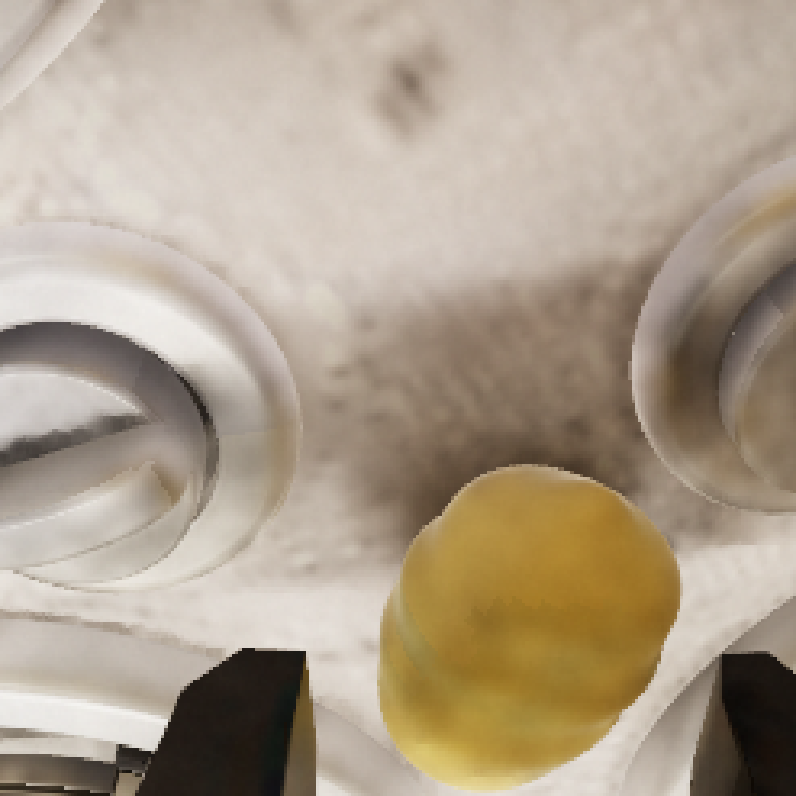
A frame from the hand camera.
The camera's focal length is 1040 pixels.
Side to side, the width of the yellow lumpy rounded food is about 0.032 meters.
The yellow lumpy rounded food is at a depth of 0.108 meters.
